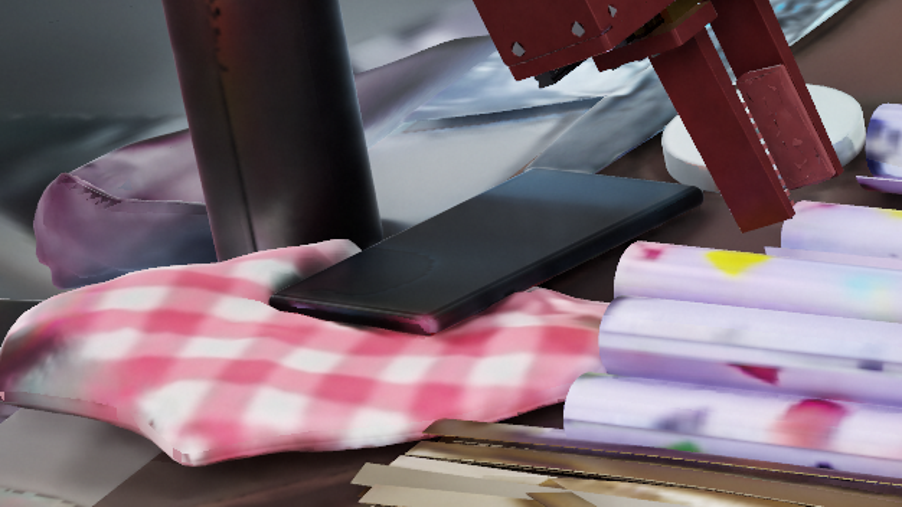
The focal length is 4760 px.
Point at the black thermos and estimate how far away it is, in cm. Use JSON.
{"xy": [309, 183], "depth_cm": 178.2}
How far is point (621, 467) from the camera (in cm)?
159.0
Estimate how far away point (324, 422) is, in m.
1.63
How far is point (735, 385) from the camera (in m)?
1.59
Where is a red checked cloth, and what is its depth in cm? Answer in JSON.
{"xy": [188, 369], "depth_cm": 165.4}
